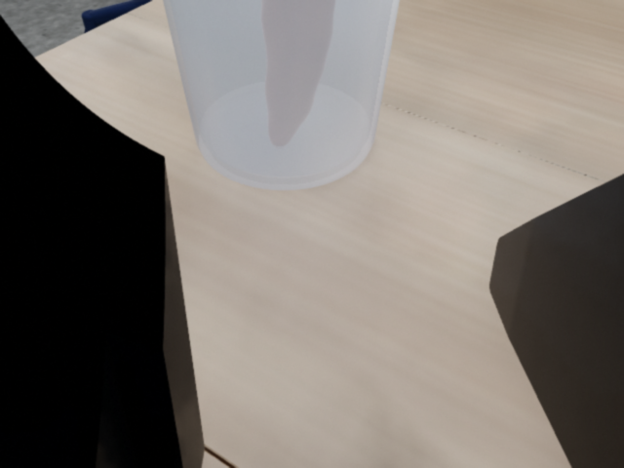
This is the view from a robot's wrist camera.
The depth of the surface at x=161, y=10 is 30.5 centimetres.
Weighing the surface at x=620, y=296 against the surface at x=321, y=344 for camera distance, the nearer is the surface at x=620, y=296.
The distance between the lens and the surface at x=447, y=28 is 29.4 centimetres.
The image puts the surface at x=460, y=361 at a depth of 15.9 centimetres.
